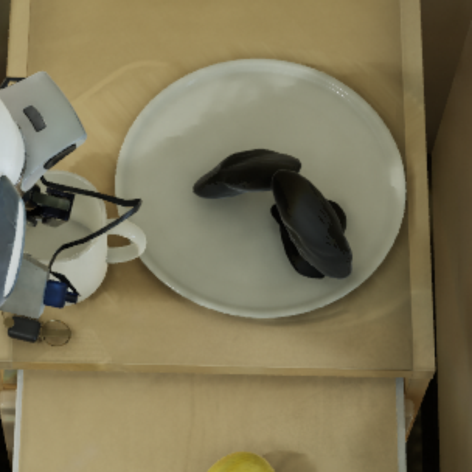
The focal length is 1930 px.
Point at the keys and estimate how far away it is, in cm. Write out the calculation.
Pixel: (19, 328)
Edges: (4, 324), (71, 335)
Size in the image = sqrt((71 - 4)**2 + (335 - 324)**2) = 68 px
Real size ~ 6.0 cm
Depth = focal length * real size / size in the image = 1930 * 6.0 / 68 = 170.3 cm
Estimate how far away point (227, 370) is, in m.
1.735
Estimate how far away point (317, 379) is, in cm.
176.1
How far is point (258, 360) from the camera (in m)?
1.728
